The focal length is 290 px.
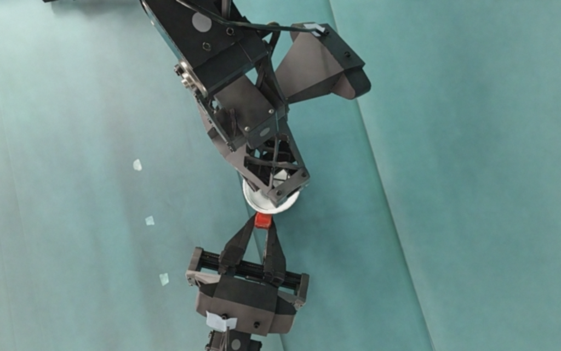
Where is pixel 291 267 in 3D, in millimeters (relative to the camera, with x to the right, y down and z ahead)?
(18, 148, 470)

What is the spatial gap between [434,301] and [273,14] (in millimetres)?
545

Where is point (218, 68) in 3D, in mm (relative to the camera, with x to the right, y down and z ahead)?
(-36, -61, 168)

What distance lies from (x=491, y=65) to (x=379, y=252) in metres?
0.314

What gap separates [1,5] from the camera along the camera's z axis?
496 mm

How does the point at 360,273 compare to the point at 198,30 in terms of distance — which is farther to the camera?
the point at 360,273

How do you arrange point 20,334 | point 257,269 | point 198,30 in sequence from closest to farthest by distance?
point 198,30 → point 257,269 → point 20,334

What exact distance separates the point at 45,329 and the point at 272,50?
0.522 meters

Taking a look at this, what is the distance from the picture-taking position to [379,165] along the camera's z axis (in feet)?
1.614

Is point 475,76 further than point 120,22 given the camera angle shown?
No

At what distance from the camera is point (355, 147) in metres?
0.502

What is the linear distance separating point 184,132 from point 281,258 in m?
0.264

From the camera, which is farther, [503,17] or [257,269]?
[257,269]

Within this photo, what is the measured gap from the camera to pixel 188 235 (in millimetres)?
466

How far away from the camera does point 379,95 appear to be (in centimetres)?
46.2

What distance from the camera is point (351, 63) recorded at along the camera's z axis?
0.832ft

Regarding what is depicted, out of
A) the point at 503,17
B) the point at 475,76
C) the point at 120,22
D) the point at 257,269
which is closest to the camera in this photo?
the point at 503,17

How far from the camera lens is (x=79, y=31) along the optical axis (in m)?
0.499

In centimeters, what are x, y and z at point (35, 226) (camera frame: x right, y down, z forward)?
(-37.9, 7.9, 45.4)

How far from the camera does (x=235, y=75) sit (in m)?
0.173

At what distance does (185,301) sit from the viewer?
1.487 ft

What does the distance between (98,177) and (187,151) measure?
0.480 feet

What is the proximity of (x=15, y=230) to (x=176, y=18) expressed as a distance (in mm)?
491
